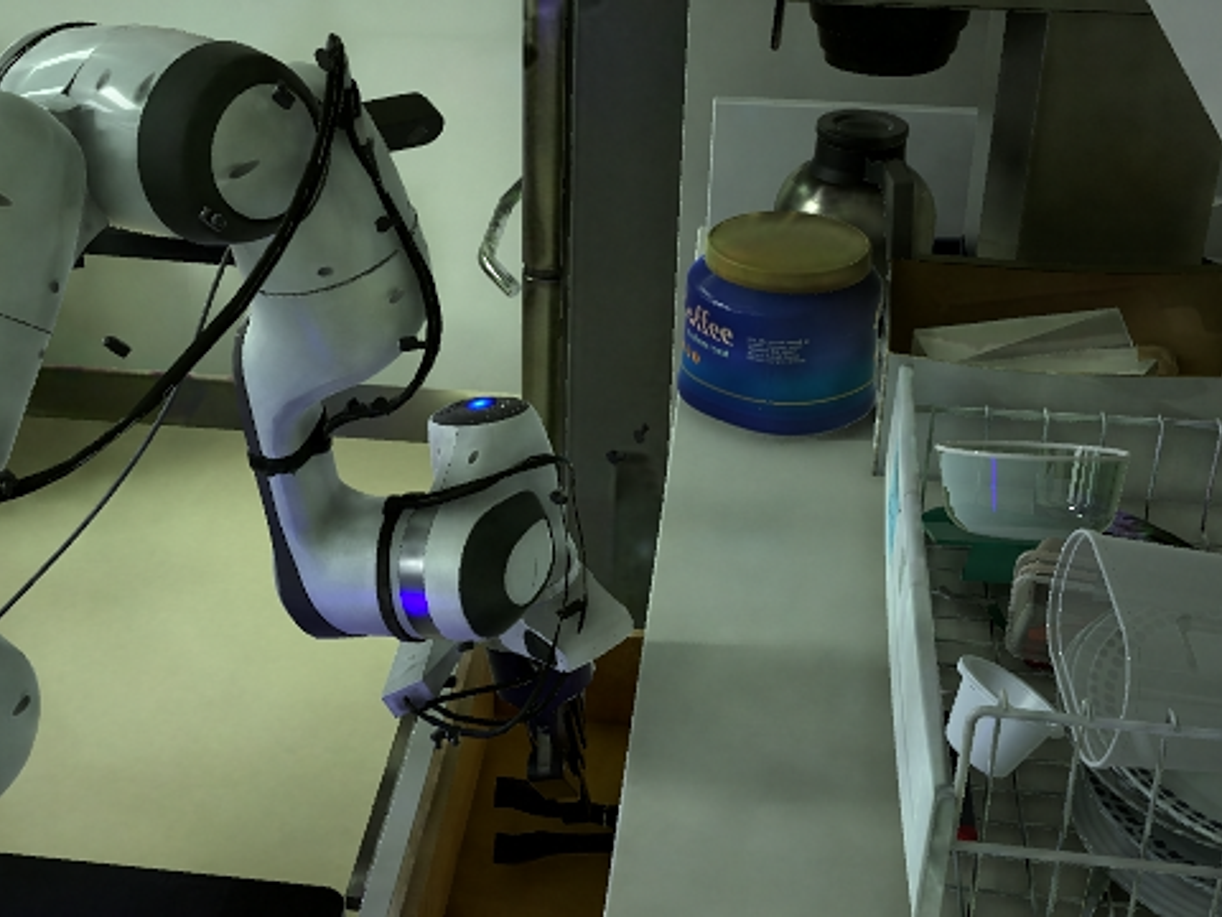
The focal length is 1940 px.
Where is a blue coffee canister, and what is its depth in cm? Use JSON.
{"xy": [754, 352], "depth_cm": 169.8}
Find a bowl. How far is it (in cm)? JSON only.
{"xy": [1090, 480], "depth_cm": 143.7}
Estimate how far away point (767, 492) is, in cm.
164.9
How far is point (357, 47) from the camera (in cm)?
316.7
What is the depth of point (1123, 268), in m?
1.76
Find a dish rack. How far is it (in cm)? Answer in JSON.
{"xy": [910, 632], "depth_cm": 125.8}
